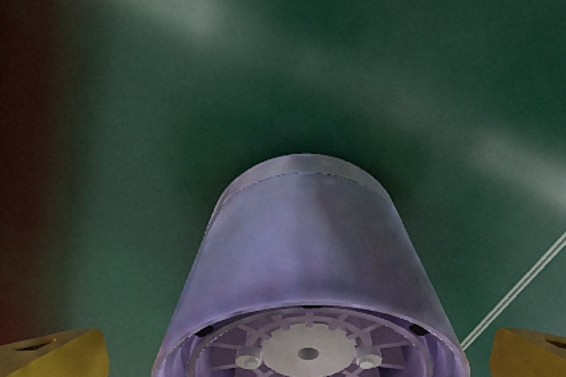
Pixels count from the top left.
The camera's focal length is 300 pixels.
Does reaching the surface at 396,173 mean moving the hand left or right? right
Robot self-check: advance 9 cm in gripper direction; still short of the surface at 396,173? No.
